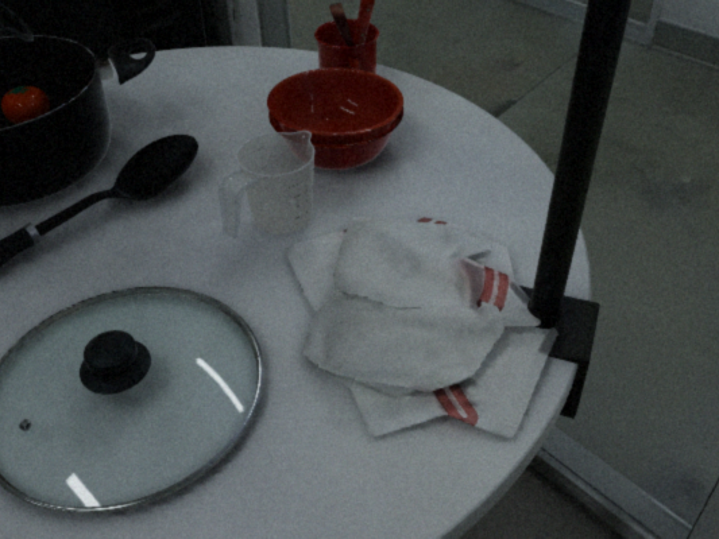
How far do you reckon the white towel near column 386, row 284 is from the black serving spoon near column 145, row 178 (cm)?
36 centimeters
What is the direct line distance between pixel column 517, row 313 and the glass pot lid near column 142, row 407 (cm)?
34 centimeters
How far is the white towel near column 386, row 284 from where the picture was taken (cm)?
71 centimeters
